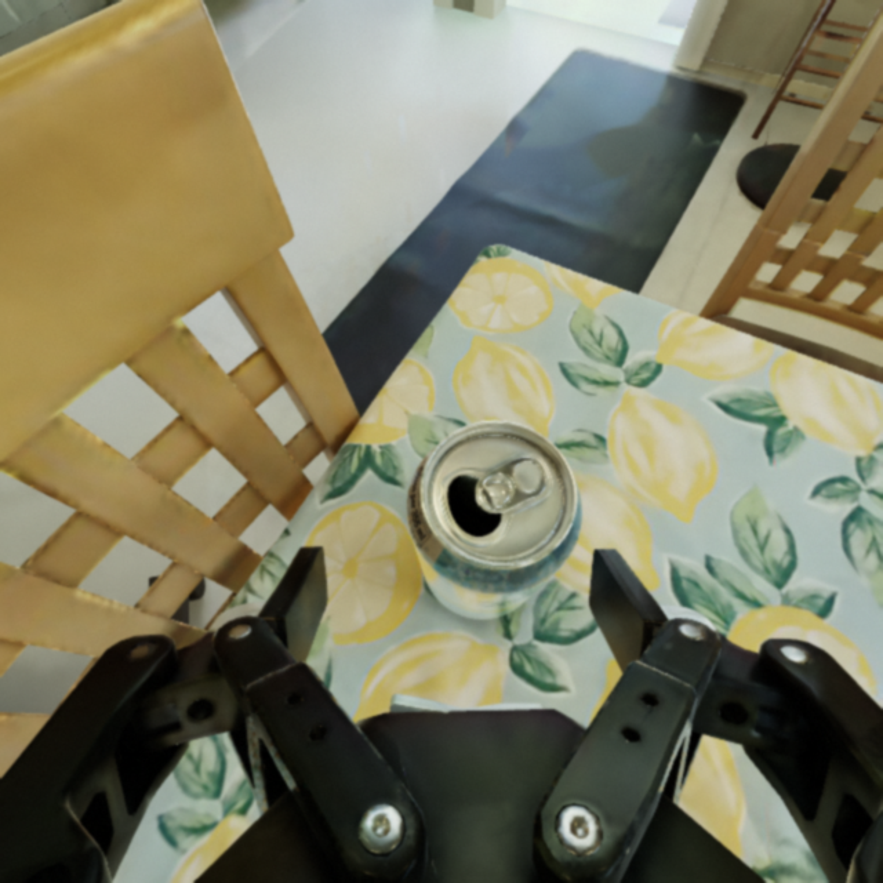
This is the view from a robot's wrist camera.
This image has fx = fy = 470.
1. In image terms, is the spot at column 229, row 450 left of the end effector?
yes
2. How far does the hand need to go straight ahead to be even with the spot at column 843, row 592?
81 mm
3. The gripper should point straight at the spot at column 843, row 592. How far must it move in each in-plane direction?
218 mm to the right, 69 mm down
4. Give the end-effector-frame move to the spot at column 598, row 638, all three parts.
79 mm to the right, 88 mm down, 68 mm forward
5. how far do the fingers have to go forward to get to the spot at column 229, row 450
104 mm
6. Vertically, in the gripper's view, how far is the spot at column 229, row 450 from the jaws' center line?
7 mm up
